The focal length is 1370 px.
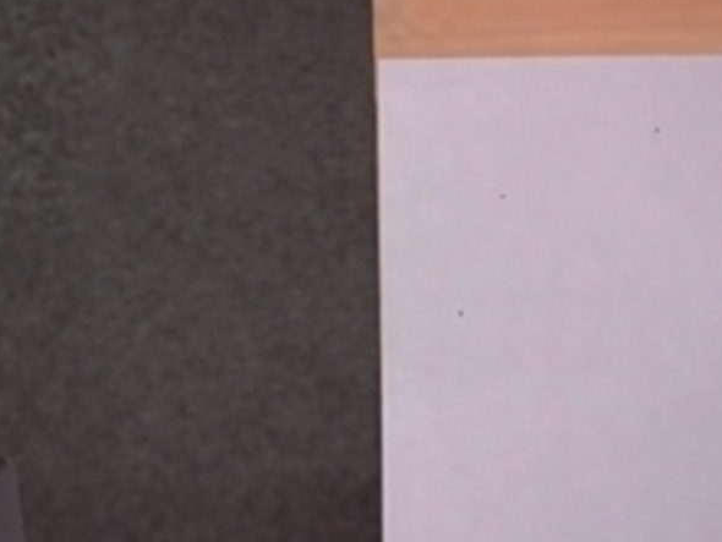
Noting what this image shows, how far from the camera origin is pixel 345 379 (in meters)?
1.090

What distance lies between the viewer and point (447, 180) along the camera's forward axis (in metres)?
0.448

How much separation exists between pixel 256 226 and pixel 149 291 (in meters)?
0.106

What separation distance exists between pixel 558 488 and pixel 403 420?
5.0 cm

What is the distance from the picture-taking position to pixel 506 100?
0.463m

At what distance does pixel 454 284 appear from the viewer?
430 mm

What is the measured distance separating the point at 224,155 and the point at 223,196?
0.136 feet

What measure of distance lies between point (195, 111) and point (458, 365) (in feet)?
2.750

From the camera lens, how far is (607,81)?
18.35 inches

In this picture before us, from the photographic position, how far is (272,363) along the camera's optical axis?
1.098 m

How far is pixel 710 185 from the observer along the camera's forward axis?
17.57 inches

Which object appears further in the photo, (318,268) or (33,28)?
(33,28)

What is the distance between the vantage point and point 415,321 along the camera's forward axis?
0.424m

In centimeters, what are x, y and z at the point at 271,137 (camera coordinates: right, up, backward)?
(-7.9, 11.7, -120.3)

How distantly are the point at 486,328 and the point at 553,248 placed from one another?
0.119 feet

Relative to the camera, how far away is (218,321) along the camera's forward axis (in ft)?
3.666

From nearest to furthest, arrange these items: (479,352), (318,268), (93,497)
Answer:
(479,352), (93,497), (318,268)

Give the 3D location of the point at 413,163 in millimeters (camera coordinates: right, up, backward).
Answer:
(17, 36, -451)

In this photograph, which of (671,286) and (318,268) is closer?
(671,286)

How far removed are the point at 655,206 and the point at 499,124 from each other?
58 millimetres

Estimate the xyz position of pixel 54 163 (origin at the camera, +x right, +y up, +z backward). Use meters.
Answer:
(-0.268, 0.094, -1.194)

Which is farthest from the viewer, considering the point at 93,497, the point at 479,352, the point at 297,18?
the point at 297,18

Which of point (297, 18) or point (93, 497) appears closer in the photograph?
point (93, 497)
